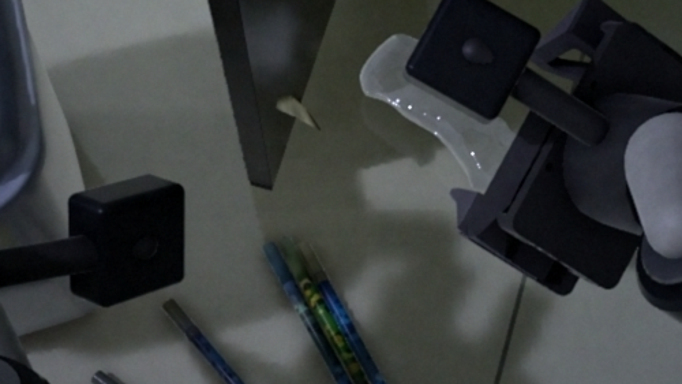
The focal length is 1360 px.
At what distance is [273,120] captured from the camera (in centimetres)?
76.2

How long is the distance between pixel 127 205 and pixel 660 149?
0.656 ft

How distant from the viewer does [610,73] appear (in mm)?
572

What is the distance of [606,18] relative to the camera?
1.973 feet

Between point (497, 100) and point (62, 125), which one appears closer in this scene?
point (497, 100)

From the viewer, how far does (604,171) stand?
54.2cm

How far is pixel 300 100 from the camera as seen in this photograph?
2.723ft

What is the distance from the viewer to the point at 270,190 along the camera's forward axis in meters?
0.820

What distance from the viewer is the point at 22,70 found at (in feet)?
1.988

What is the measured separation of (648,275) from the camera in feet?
1.606

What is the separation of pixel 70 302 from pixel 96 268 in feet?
0.823

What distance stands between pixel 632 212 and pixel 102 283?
0.206m

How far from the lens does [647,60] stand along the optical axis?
1.900ft

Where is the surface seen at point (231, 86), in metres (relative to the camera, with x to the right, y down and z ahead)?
(-0.055, -0.053, 0.697)

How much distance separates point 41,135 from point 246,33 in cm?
10.7

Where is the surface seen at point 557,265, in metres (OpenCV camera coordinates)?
(0.098, 0.033, 0.612)

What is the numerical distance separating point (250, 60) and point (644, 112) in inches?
8.26

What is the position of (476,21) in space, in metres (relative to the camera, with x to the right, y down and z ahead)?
(0.053, -0.067, 0.532)

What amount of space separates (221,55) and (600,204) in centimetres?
21.1
